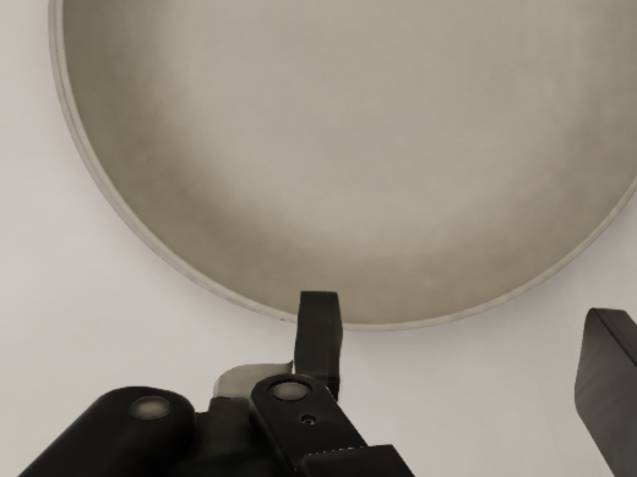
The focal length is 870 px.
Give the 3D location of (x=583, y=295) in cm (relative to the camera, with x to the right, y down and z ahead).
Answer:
(10.9, 2.3, 35.5)

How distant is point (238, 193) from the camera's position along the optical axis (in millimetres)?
334

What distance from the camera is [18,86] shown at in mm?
339

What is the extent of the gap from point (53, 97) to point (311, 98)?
10.0 cm

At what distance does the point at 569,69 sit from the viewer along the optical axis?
329 millimetres

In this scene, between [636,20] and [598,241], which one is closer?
[636,20]

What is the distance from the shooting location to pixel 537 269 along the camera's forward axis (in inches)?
11.73

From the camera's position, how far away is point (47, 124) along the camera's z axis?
340mm

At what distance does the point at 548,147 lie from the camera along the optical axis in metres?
0.329

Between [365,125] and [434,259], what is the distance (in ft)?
0.189

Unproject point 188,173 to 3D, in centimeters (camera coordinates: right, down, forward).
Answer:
(-4.9, -2.5, 33.1)

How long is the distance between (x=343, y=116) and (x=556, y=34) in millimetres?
88

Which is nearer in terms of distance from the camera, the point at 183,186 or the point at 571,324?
the point at 183,186

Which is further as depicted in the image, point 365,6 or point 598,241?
point 598,241

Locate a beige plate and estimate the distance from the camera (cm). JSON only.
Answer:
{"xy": [54, 48], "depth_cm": 29.6}

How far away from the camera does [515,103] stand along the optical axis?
0.332 m

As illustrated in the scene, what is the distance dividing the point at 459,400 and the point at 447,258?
0.207ft

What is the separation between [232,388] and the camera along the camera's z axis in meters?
0.133
